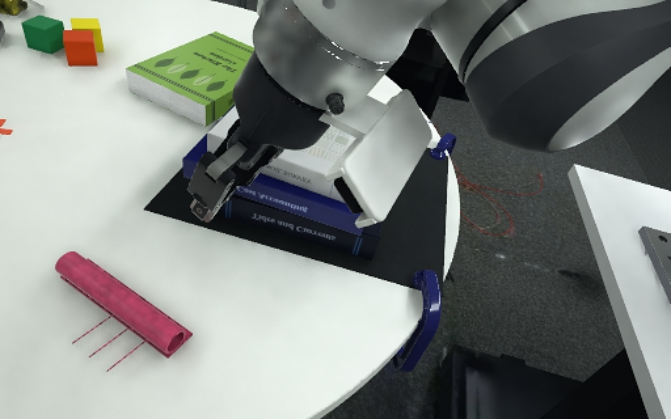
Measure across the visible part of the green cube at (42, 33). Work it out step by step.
True span ≈ 6.7 cm
Opposite edges: (38, 50), (47, 17)
Apparent span = √((47 − 38)² + (50 − 17)²) = 34 px
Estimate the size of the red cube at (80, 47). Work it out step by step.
True span ≈ 6.8 cm
Opposite edges: (80, 30), (80, 66)
Apparent span = 66 − 30 = 36 px
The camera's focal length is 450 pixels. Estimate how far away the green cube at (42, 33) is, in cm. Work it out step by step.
Depth = focal length × true span / apparent span = 450 × 6.7 / 34 = 88.7 cm
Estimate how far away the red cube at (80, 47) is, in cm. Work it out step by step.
Depth = focal length × true span / apparent span = 450 × 6.8 / 36 = 85.0 cm
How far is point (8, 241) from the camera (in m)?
0.542
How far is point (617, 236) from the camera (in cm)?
75.3
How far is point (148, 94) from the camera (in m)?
0.805
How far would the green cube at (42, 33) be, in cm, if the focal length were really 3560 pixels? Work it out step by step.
Depth = focal length × true span / apparent span = 3560 × 6.7 / 34 = 701.5 cm
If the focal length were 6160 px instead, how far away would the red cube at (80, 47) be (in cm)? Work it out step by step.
Depth = focal length × true span / apparent span = 6160 × 6.8 / 36 = 1163.6 cm
